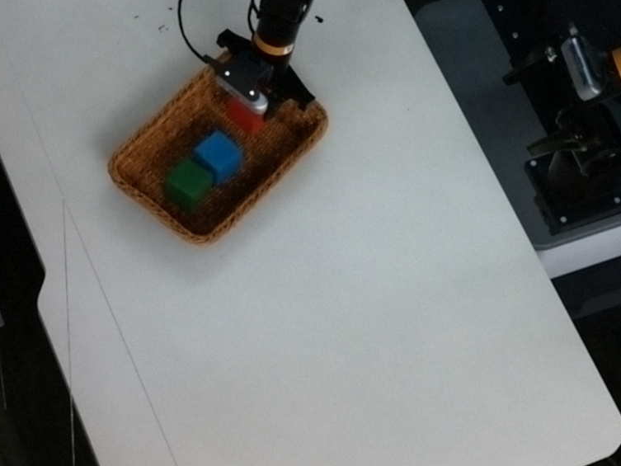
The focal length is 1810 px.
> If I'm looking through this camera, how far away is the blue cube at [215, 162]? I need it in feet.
It's about 8.4 ft away.
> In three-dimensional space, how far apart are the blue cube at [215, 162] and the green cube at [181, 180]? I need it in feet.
Around 0.2 ft, point to point.
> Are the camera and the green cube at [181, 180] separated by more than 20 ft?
Nope
